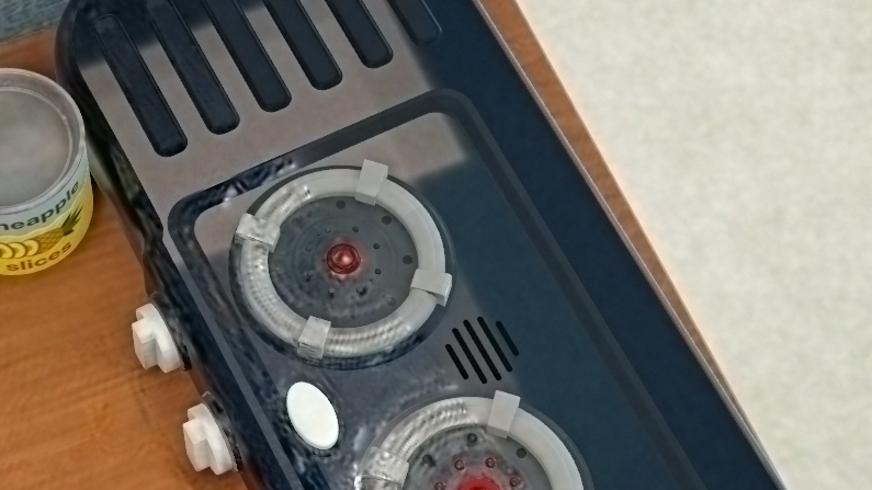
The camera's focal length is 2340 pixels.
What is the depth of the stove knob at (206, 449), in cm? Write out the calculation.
Actual size ≈ 2.9 cm
Edges: (187, 410), (219, 474)
Size in pixels = √((219 - 187)² + (474 - 410)²) = 72 px
Depth = focal length · actual size / size in pixels = 2340 · 2.9 / 72 = 94.2 cm
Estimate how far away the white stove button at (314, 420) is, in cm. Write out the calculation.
Actual size ≈ 2.9 cm
Edges: (296, 383), (328, 448)
Size in pixels = √((328 - 296)² + (448 - 383)²) = 72 px
Depth = focal length · actual size / size in pixels = 2340 · 2.9 / 72 = 94.2 cm
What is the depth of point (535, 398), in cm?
90.7
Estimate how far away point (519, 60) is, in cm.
102.1
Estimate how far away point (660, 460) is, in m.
0.897
